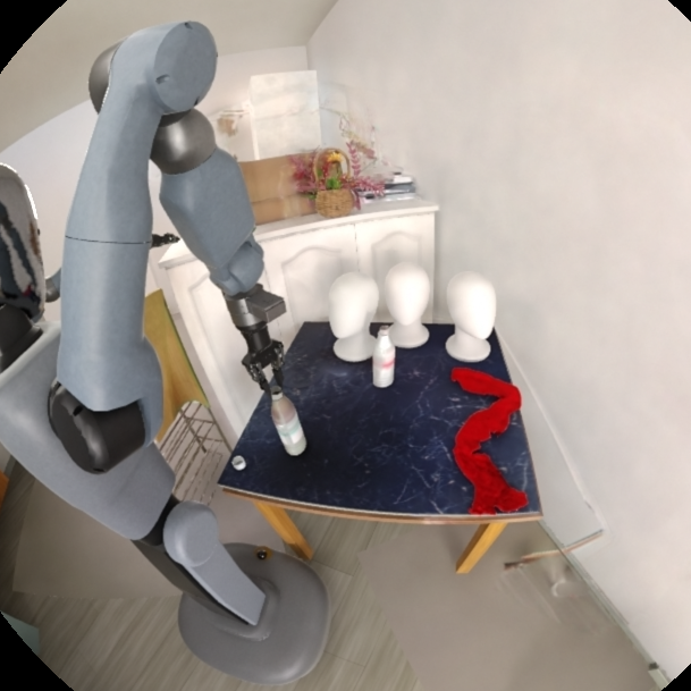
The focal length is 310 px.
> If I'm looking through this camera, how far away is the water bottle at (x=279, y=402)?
67.8 centimeters or so.
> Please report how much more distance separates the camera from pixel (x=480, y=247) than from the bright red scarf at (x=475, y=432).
35.7 centimeters farther.
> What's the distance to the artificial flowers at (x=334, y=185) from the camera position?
Maybe 111.9 centimeters.
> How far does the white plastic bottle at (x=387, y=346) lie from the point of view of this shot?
Around 88.2 centimeters.
